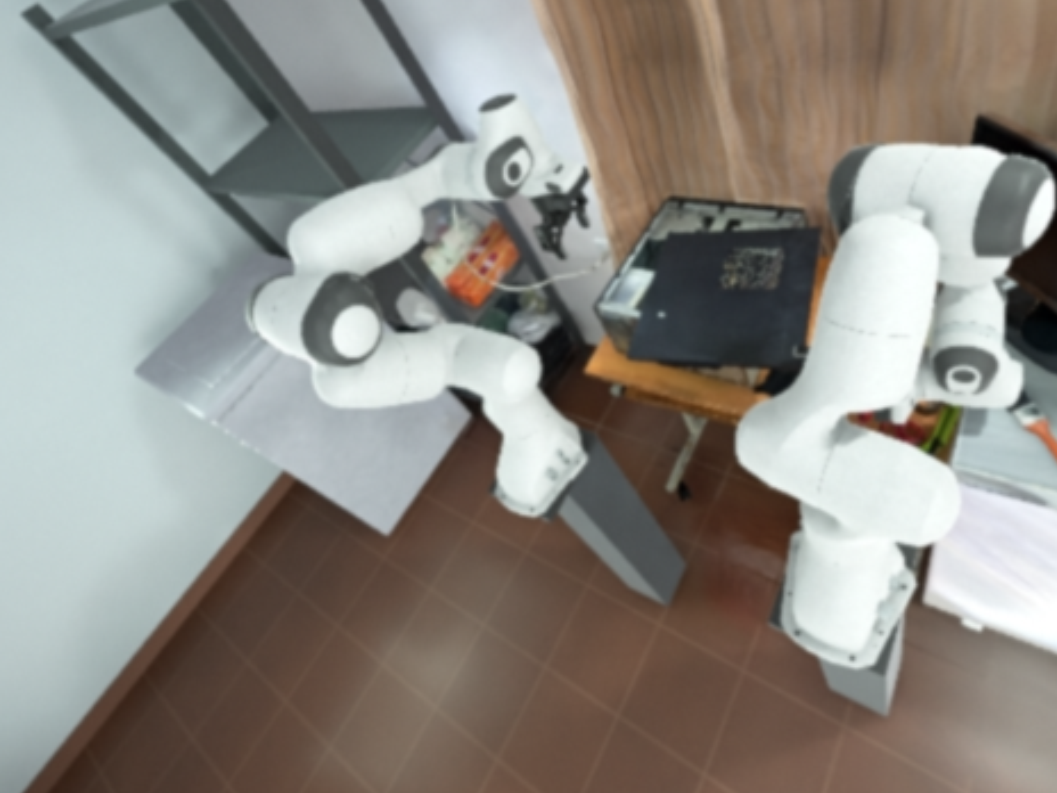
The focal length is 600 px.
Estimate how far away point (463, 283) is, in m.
2.015
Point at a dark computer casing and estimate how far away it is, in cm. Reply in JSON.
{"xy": [752, 340], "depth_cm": 120.4}
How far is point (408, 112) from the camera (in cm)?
177.7
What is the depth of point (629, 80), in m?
1.340
